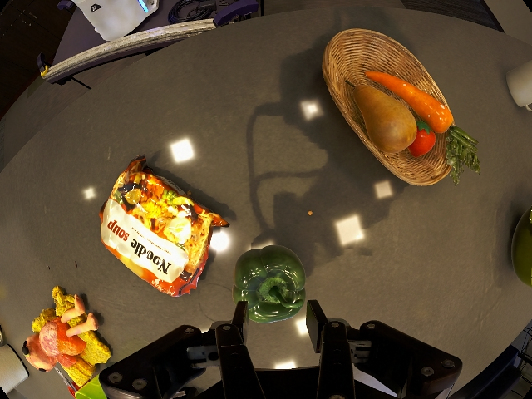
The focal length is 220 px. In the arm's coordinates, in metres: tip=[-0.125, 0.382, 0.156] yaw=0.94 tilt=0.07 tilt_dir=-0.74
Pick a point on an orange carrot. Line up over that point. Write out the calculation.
Orange carrot: pixel (443, 122)
Going straight down, the gripper lands at: (274, 278)
Offset right in the picture ≈ 0.216 m
Offset up in the picture ≈ 0.172 m
Picture right, in the arm's axes = (cos(yaw), sin(yaw)) = (cos(0.94), sin(0.94)) = (0.590, 0.808)
Picture up, in the arm's axes = (-sin(yaw), cos(yaw)) = (-0.808, 0.590)
Move = offset right × picture right + offset up × picture up = 0.216 × (0.590, 0.808) + 0.172 × (-0.808, 0.590) = (-0.012, 0.276) m
New position = tip + move = (-0.125, 0.382) + (-0.012, 0.276) = (-0.137, 0.658) m
Length of the move = √((-0.012)² + 0.276²) = 0.276 m
Lined up already (within 0.02 m)? 0.276 ≥ 0.02, so no
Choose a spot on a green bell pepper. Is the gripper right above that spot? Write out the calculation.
Green bell pepper: pixel (266, 298)
Going straight down, the gripper lands at: (274, 278)
Offset right in the picture ≈ -0.007 m
Offset up in the picture ≈ -0.020 m
Picture right, in the arm's axes = (cos(yaw), sin(yaw)) = (cos(0.94), sin(0.94)) = (0.590, 0.808)
Picture up, in the arm's axes = (-sin(yaw), cos(yaw)) = (-0.808, 0.590)
Move = offset right × picture right + offset up × picture up = -0.007 × (0.590, 0.808) + (-0.020) × (-0.808, 0.590) = (0.012, -0.017) m
New position = tip + move = (-0.125, 0.382) + (0.012, -0.017) = (-0.113, 0.365) m
Length of the move = √(0.012² + (-0.017)²) = 0.021 m
Lined up (within 0.02 m)? 0.021 ≥ 0.02, so no
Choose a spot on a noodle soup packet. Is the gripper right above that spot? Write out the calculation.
Noodle soup packet: pixel (175, 222)
Going straight down, the gripper lands at: (274, 278)
Offset right in the picture ≈ -0.114 m
Offset up in the picture ≈ 0.049 m
Picture right, in the arm's axes = (cos(yaw), sin(yaw)) = (cos(0.94), sin(0.94)) = (0.590, 0.808)
Picture up, in the arm's axes = (-sin(yaw), cos(yaw)) = (-0.808, 0.590)
Move = offset right × picture right + offset up × picture up = -0.114 × (0.590, 0.808) + 0.049 × (-0.808, 0.590) = (-0.107, -0.063) m
New position = tip + move = (-0.125, 0.382) + (-0.107, -0.063) = (-0.232, 0.319) m
Length of the move = √((-0.107)² + (-0.063)²) = 0.124 m
Lined up (within 0.02 m)? 0.124 ≥ 0.02, so no
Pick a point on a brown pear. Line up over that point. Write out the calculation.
Brown pear: pixel (391, 117)
Going straight down, the gripper lands at: (274, 278)
Offset right in the picture ≈ 0.132 m
Offset up in the picture ≈ 0.167 m
Picture right, in the arm's axes = (cos(yaw), sin(yaw)) = (cos(0.94), sin(0.94)) = (0.590, 0.808)
Picture up, in the arm's axes = (-sin(yaw), cos(yaw)) = (-0.808, 0.590)
Move = offset right × picture right + offset up × picture up = 0.132 × (0.590, 0.808) + 0.167 × (-0.808, 0.590) = (-0.057, 0.205) m
New position = tip + move = (-0.125, 0.382) + (-0.057, 0.205) = (-0.182, 0.587) m
Length of the move = √((-0.057)² + 0.205²) = 0.213 m
Lined up already (within 0.02 m)? 0.213 ≥ 0.02, so no
